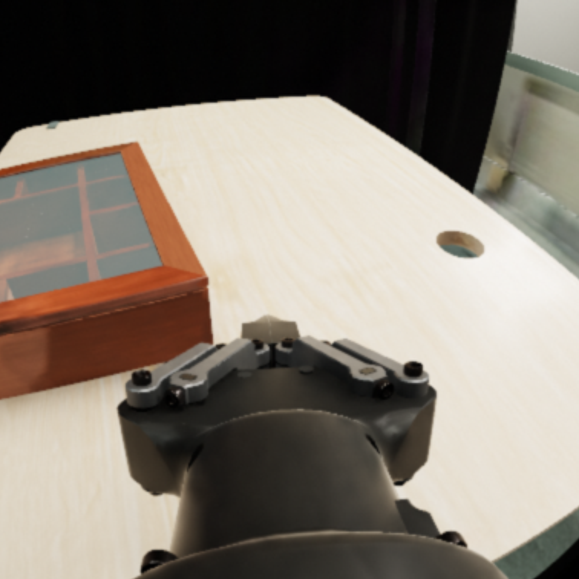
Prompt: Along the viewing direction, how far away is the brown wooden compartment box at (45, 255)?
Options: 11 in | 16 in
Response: 11 in

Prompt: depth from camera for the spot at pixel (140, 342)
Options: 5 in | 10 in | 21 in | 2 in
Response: 10 in

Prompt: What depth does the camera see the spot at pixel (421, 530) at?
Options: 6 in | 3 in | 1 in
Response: 3 in

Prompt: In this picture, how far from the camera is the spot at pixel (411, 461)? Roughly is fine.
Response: 5 in

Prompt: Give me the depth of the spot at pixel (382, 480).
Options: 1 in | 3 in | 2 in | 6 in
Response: 3 in

